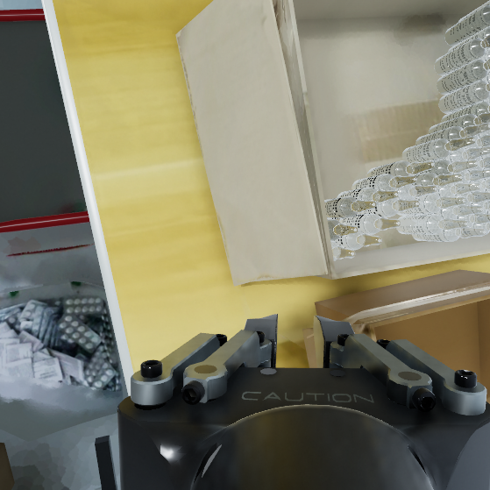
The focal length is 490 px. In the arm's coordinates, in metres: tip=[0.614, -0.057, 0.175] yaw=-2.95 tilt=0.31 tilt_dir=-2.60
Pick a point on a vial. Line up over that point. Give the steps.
Vial: pixel (461, 56)
Going straight down, the gripper lands at: (224, 280)
Error right in the image ≈ 0.199 m
Error up in the image ≈ 0.206 m
Image right, in the arm's axes = (cos(yaw), sin(yaw)) = (cos(-2.95), sin(-2.95)) = (-0.982, -0.190)
Image up, in the arm's axes = (-sin(yaw), cos(yaw)) = (0.190, -0.982)
Move = error right × image right + error up × image up = 0.199 × (-0.982, -0.190) + 0.206 × (0.190, -0.982) = (-0.156, -0.240) m
New position = tip + move = (0.614, -0.057) + (-0.156, -0.240) = (0.458, -0.297) m
Length of the move = √((-0.156)² + (-0.240)²) = 0.286 m
Lined up to begin with (within 0.02 m)? 0.286 ≥ 0.02, so no
